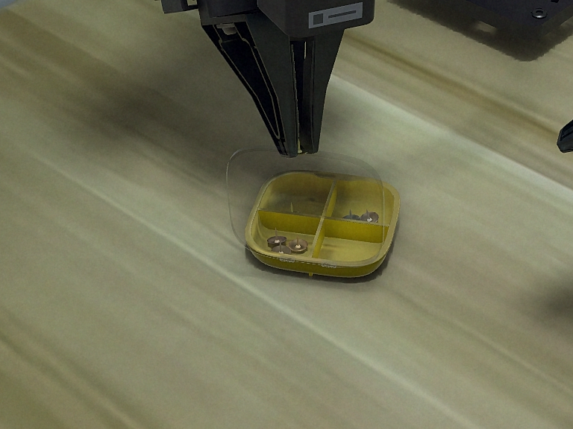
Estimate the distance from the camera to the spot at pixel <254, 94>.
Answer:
627 millimetres
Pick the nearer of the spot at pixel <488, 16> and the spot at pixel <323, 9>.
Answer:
the spot at pixel <323, 9>
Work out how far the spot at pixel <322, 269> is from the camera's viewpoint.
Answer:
611 millimetres
